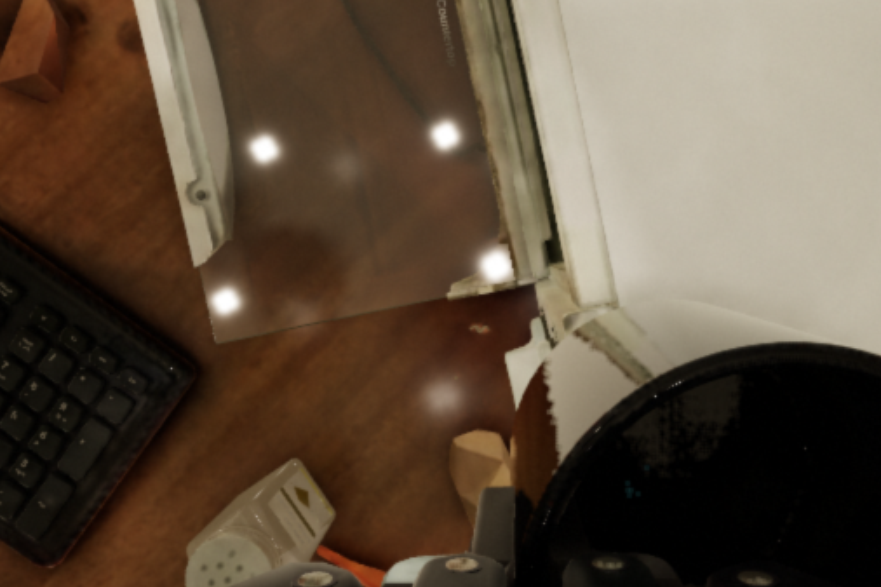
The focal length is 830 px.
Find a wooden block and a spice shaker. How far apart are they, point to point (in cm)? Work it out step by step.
Wooden block: at (30, 35), depth ≈ 44.3 cm
Spice shaker: at (282, 507), depth ≈ 40.7 cm
Offset across the image ≈ 28.0 cm
Depth offset = 44.3 − 40.7 = 3.6 cm
Total distance = √(offset across the image² + depth offset²) = √(28.0² + 3.6²) = 28.2 cm
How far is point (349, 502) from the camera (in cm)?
47.0
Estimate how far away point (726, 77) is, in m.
0.265
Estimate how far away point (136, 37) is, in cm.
46.6
